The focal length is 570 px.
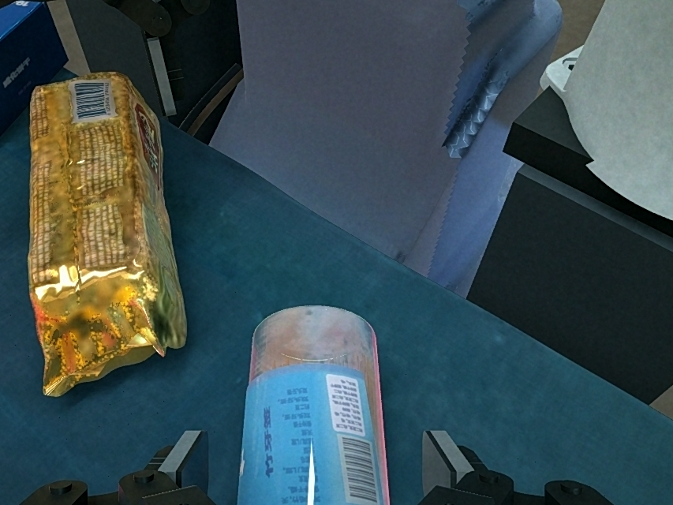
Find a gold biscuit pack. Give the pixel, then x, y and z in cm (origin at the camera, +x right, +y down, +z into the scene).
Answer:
[93,313], at (-9.7, 2.4, 22.3)

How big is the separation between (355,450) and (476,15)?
350 millimetres

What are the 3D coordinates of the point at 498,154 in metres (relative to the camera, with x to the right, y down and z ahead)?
(0.174, -0.106, 0.622)

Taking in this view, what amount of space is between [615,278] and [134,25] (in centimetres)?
45.6

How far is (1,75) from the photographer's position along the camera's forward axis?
33.2 centimetres

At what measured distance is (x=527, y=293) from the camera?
0.402m

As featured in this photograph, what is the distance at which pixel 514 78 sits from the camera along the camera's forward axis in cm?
51.7

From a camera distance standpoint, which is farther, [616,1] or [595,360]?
[595,360]

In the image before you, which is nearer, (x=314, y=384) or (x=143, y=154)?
(x=314, y=384)

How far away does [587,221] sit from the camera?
33.2 cm

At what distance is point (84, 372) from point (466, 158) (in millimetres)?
386

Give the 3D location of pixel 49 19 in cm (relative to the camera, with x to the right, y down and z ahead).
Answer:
(-18.7, -15.1, 36.2)

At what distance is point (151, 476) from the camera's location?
0.140m

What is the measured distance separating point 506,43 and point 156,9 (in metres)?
0.354

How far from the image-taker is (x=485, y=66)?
19.27 inches

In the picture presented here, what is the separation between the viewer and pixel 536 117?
337 millimetres

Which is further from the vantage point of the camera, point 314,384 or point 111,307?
point 111,307

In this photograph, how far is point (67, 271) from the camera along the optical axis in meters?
0.220
